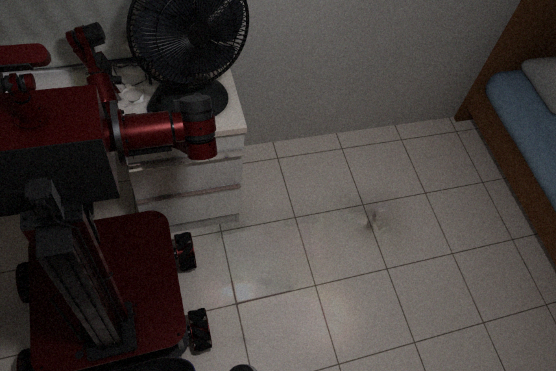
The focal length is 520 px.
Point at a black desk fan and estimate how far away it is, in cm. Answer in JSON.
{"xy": [179, 39], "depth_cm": 163.9}
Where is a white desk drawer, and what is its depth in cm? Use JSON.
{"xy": [176, 208], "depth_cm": 233.1}
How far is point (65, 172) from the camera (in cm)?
130.5
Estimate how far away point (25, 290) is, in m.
2.135
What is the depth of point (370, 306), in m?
2.522
